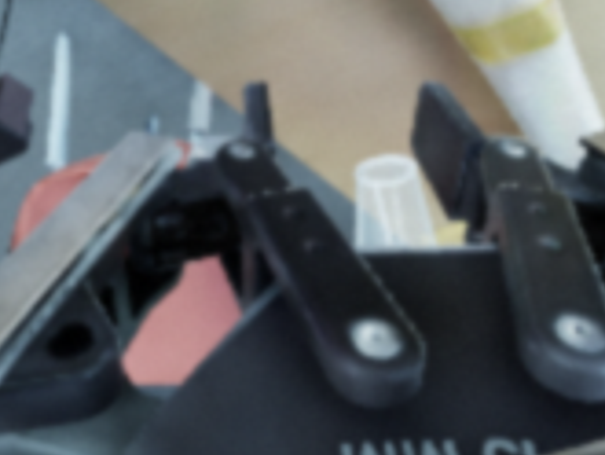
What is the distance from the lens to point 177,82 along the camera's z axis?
5.222ft

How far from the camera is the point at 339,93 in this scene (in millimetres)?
496

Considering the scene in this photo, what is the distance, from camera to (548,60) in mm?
376

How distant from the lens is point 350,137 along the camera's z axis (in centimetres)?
56.4

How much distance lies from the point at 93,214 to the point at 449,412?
0.191 feet

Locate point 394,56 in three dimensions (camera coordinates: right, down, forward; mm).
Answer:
(69, -135, 454)

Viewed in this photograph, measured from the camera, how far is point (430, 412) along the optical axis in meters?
0.08

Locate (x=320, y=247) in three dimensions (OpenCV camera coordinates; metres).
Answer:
(0.002, 0.002, 0.091)

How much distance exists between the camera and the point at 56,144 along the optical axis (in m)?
1.27

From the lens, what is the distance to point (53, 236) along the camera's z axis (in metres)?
0.09

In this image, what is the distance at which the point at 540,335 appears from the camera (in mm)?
79

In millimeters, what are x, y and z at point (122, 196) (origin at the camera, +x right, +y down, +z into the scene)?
(-31, -6, 98)

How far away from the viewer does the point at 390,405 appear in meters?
0.07
